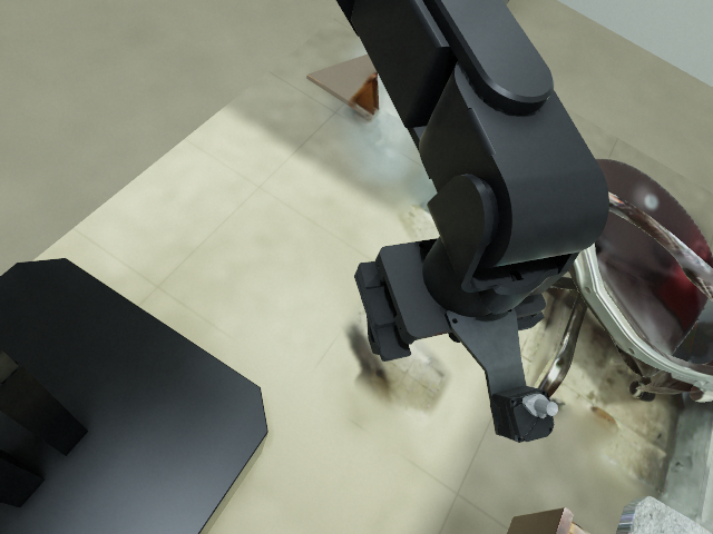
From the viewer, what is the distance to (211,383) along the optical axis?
3.267 ft

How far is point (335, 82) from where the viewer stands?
181.7 cm

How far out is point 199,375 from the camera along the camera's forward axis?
99.9 centimetres

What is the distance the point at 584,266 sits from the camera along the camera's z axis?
104.5 cm

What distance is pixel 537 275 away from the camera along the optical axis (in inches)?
11.44

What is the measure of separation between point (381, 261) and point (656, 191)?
1116 mm

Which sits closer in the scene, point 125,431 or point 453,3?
point 453,3

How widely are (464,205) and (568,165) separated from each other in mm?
54

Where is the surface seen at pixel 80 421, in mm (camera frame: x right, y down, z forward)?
(-487, 273, 915)

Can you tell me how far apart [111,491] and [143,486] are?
0.161 ft

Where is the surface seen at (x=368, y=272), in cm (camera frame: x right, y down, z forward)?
(0.8, 0.3, 34.7)

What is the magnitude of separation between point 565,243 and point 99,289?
1.00 m

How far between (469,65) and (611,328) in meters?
0.92

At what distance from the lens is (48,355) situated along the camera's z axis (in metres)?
0.96

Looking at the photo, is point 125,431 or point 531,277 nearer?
point 531,277

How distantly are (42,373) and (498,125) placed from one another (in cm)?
97.4

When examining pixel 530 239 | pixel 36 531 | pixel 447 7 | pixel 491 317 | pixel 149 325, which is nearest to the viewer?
pixel 530 239

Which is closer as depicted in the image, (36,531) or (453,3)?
(453,3)

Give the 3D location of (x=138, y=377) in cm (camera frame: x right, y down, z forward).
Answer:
(-40.9, 20.8, 97.3)

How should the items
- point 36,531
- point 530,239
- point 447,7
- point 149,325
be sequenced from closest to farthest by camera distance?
point 530,239 < point 447,7 < point 36,531 < point 149,325

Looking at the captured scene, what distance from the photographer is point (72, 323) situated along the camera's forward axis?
99.6 centimetres

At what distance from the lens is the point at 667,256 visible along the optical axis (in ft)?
3.75

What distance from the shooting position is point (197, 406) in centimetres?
97.0
